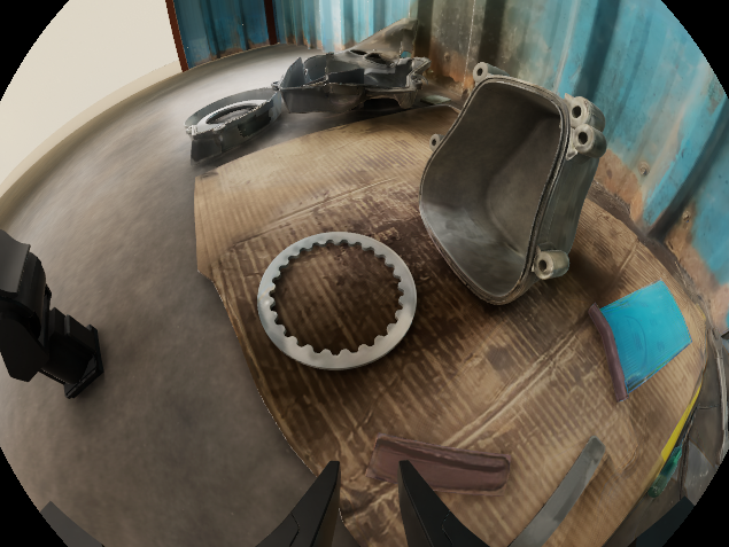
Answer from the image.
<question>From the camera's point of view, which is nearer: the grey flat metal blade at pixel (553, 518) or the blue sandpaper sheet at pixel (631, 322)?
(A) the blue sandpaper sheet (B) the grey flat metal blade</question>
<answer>B</answer>
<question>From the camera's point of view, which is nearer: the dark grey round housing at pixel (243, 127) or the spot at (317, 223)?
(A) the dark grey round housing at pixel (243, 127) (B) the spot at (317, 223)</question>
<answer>B</answer>
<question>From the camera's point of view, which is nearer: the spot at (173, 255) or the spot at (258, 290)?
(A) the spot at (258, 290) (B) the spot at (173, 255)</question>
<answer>A</answer>
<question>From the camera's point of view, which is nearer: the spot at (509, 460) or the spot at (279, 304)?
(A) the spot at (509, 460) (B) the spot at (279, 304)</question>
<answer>A</answer>
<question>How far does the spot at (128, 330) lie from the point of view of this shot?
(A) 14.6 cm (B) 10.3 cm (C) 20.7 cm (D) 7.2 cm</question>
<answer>C</answer>
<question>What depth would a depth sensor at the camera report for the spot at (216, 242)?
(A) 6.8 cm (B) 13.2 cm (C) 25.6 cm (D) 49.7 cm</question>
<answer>C</answer>
